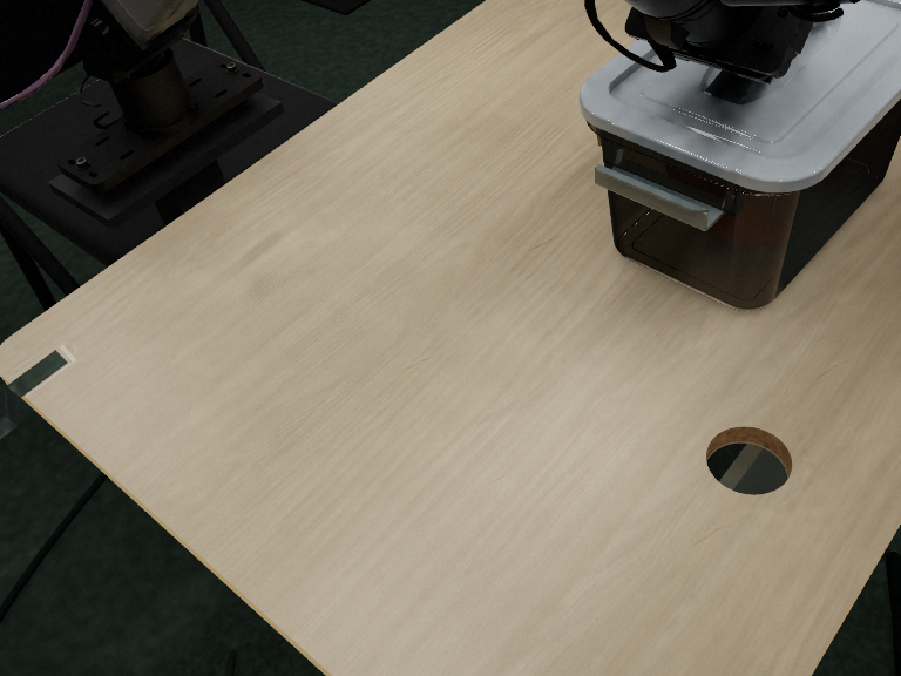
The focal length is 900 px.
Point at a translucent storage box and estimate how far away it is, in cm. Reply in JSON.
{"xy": [681, 241], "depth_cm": 61.5}
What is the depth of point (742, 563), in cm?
50.5
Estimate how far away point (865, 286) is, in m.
0.63
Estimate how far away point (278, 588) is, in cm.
53.2
